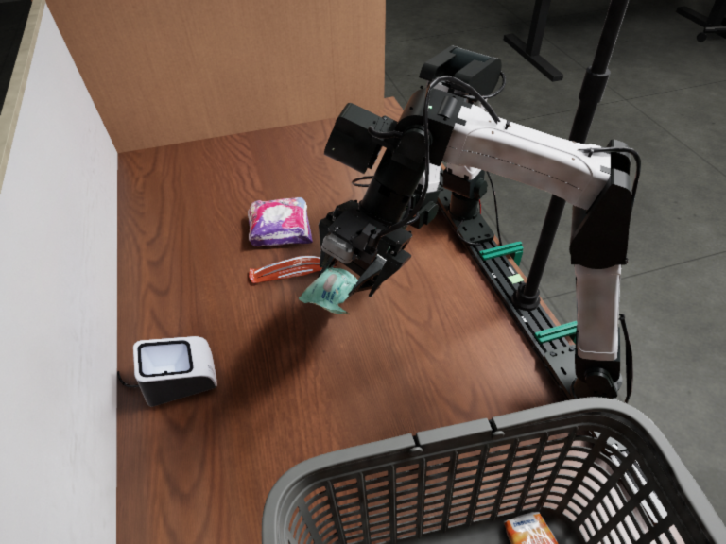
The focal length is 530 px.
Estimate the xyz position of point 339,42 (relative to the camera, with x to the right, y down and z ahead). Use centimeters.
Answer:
(-6.3, -62.0, 143.6)

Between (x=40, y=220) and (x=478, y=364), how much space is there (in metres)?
0.777

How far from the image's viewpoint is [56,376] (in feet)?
2.417

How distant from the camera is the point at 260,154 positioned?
147.4 centimetres

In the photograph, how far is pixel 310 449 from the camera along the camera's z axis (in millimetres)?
878

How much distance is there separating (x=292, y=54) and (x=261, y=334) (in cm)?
80.4

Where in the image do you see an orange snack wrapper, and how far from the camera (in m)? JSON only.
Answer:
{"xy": [295, 269], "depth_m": 1.139}

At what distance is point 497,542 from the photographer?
747 millimetres

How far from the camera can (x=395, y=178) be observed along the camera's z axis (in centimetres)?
66.7

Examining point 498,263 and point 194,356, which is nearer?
point 194,356

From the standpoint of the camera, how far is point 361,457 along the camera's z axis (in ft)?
1.877

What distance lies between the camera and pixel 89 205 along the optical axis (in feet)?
3.614

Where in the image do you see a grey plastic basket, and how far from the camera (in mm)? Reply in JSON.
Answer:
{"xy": [327, 469], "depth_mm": 574}

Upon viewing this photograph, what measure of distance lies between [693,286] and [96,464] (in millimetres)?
2134

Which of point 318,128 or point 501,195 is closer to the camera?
point 318,128

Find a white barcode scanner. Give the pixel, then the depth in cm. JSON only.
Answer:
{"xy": [166, 376], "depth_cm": 88.9}

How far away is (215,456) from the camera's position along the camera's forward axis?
0.873 m

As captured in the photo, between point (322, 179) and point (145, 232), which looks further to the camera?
point (322, 179)

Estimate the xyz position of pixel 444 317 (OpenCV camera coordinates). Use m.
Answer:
(0.163, 0.092, 1.060)

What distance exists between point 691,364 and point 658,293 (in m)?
0.325
